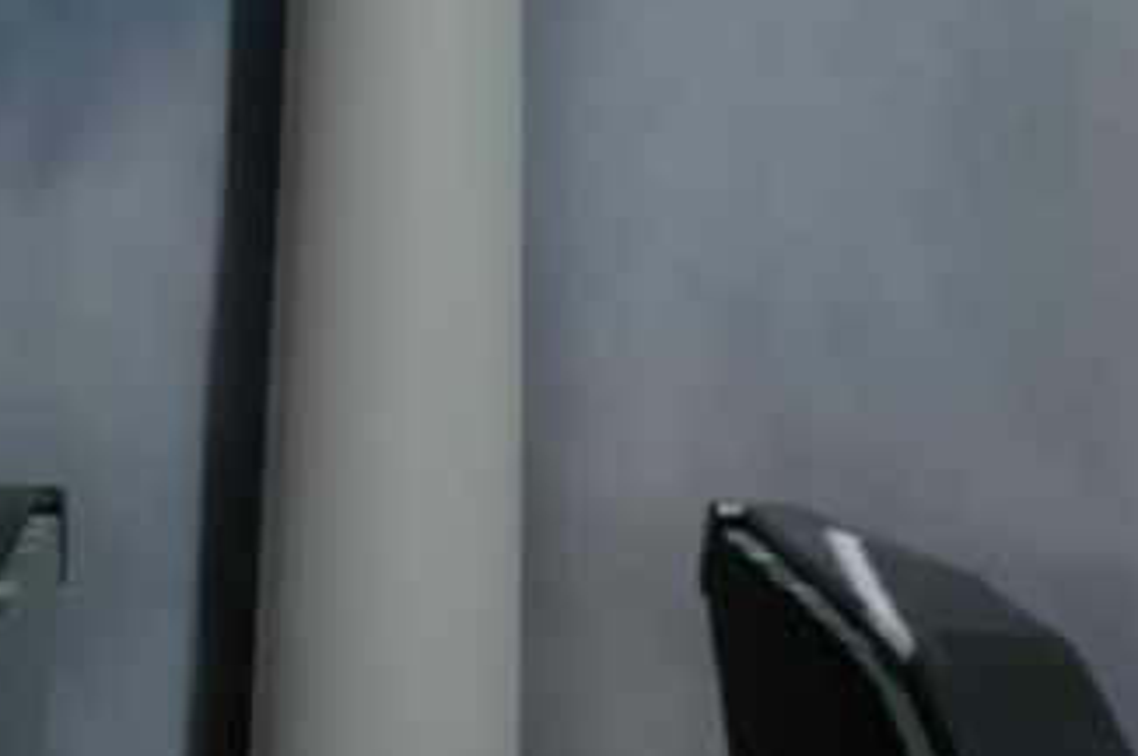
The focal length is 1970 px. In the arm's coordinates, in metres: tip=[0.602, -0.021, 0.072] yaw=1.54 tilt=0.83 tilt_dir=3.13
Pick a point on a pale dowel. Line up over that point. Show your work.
Pale dowel: pixel (365, 274)
Spot straight below the gripper: (392, 562)
Gap right in the image ≈ -0.003 m
Gap up in the image ≈ 0.018 m
Image right, in the arm's axes = (cos(yaw), sin(yaw)) = (cos(1.54), sin(1.54)) = (0.031, 1.000)
Image up, in the arm's axes = (-sin(yaw), cos(yaw)) = (-1.000, 0.031)
Move = gap right · image right + gap up · image up = -0.003 · (0.031, 1.000) + 0.018 · (-1.000, 0.031) = (-0.018, -0.002) m
Goal = tip + move = (0.602, -0.021) + (-0.018, -0.002) = (0.584, -0.023) m
Length of the move = √((-0.018)² + (-0.002)²) = 0.018 m
Lined up already (within 0.02 m)? 0.018 < 0.02, so yes
